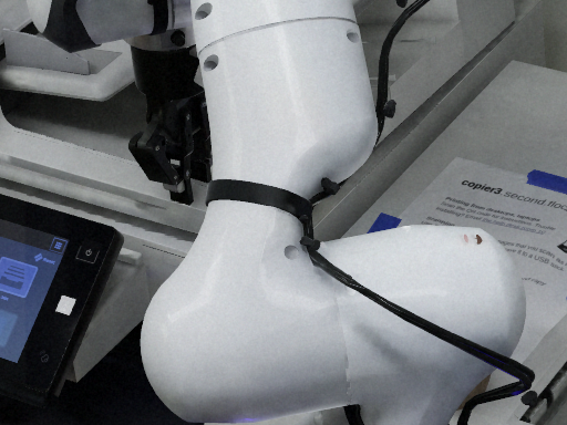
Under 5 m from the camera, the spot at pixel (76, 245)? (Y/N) Y
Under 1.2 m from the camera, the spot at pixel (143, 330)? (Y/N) N
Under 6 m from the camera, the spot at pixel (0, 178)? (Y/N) Y
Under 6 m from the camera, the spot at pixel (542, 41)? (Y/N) Y
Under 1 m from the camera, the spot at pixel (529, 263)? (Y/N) N
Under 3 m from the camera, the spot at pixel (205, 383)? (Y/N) Y
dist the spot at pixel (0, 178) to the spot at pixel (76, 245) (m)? about 0.19 m
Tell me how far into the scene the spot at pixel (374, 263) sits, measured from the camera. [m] about 1.81 m
